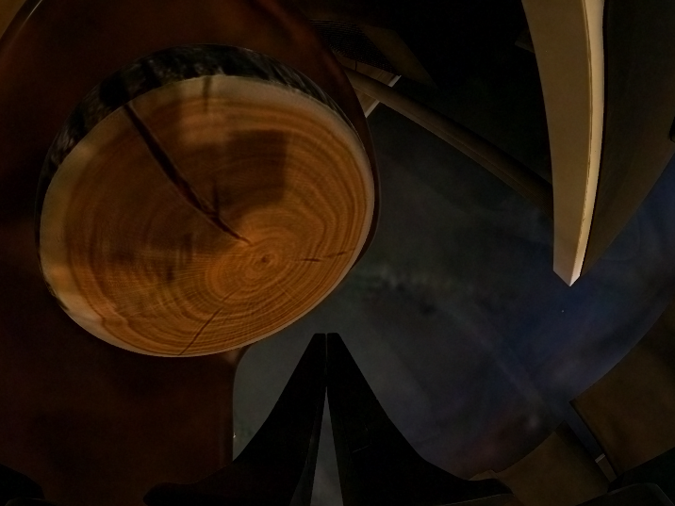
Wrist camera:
end effector tip to the round log print cushion near 258,211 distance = 8 inches.
the spot at 242,155 z distance from camera = 10 inches.
the spot at 301,81 depth along approach from fingertips = 9 inches.
